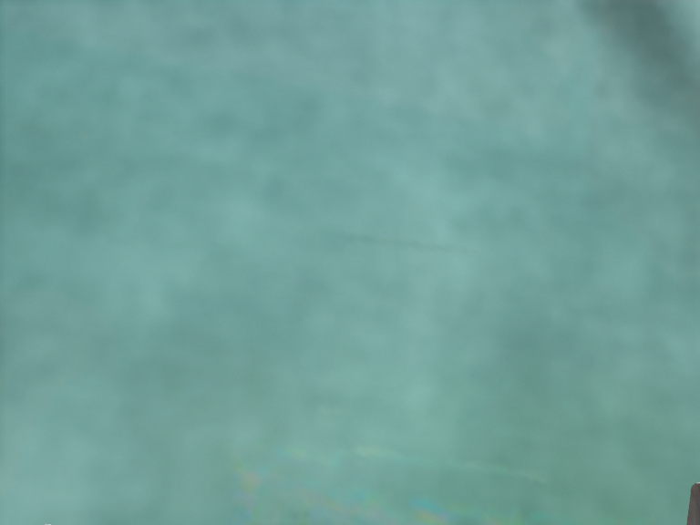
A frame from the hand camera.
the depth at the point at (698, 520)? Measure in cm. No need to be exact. Estimated at 11 cm.
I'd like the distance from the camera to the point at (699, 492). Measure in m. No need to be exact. It's roughly 0.11 m from the lens.
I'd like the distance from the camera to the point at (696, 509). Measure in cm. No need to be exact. The depth is 11 cm.
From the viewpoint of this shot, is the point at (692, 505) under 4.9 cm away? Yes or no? no
